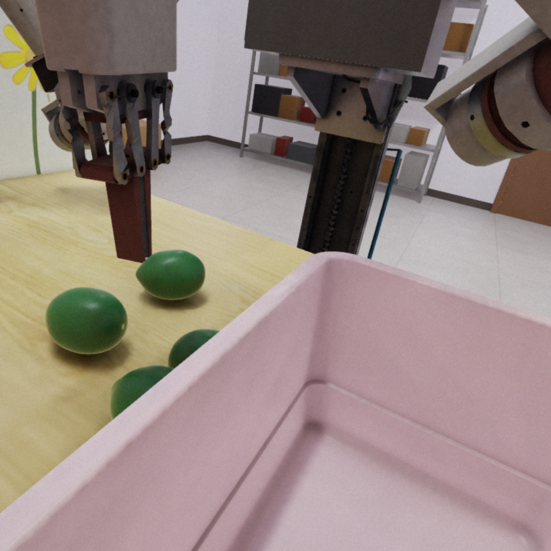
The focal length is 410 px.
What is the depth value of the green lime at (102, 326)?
Approximately 32.8 centimeters.

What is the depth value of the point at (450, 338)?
Approximately 26.5 centimeters.

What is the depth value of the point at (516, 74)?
Approximately 26.9 centimeters.

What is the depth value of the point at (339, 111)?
Approximately 79.7 centimeters.

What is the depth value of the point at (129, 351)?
Approximately 36.9 centimeters.

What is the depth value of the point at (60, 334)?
Approximately 32.8 centimeters.

